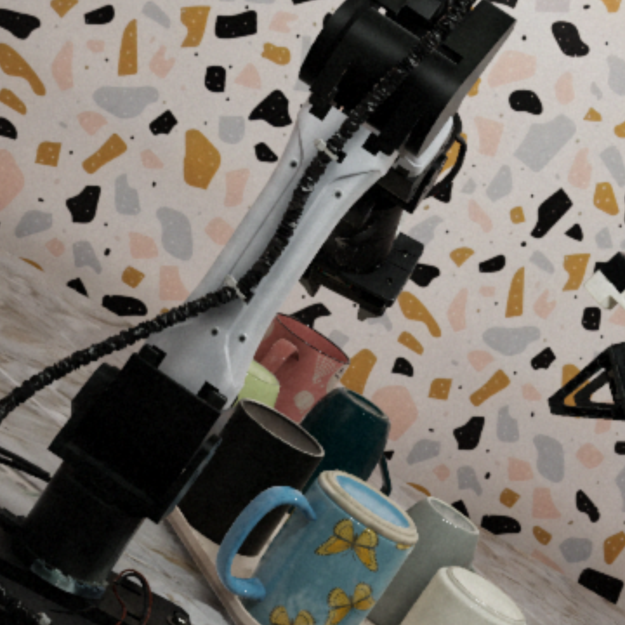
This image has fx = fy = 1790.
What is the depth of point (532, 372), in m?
2.012
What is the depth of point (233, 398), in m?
1.125
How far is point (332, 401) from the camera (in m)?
1.573
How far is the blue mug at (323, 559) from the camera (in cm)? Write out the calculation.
Actual span ≈ 11.8 cm
Edge pixels: (246, 506), (378, 598)
Span in the image = √((378 − 246)² + (598 − 506)²) = 161 px
Depth = focal length × actual span / span in the image = 1790 × 11.8 / 161 = 131.2 cm
